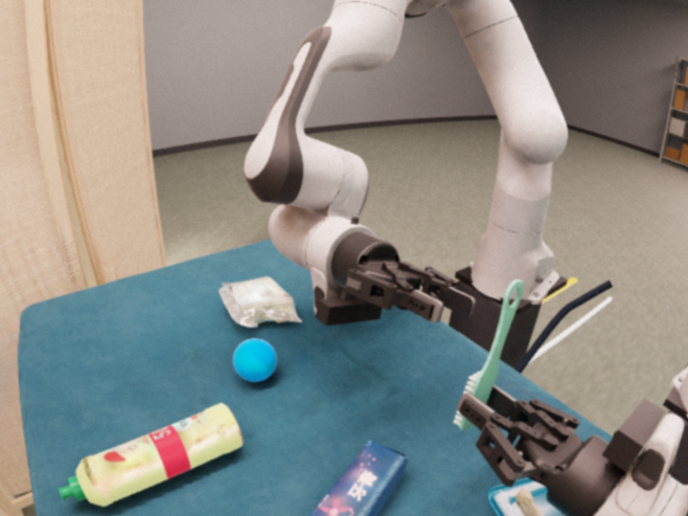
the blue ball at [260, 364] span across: 6.2 cm.
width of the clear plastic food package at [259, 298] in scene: 11.9 cm.
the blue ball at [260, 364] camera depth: 60.5 cm.
